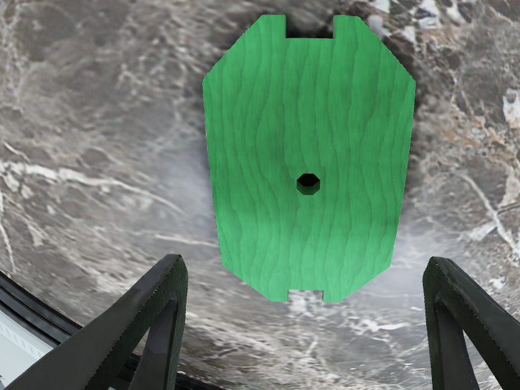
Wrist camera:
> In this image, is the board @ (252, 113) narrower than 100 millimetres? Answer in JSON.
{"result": true}
